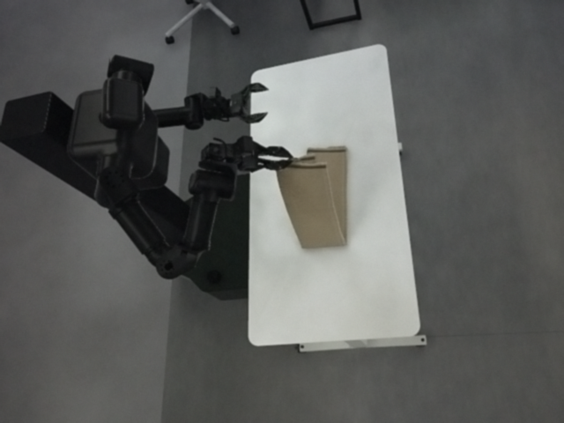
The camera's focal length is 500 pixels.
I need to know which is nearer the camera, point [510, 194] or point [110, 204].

point [110, 204]

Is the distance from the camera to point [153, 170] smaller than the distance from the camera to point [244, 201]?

yes

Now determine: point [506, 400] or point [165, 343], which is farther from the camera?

point [165, 343]

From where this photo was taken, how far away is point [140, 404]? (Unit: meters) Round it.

2.6m

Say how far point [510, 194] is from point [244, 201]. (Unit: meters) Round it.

1.3m

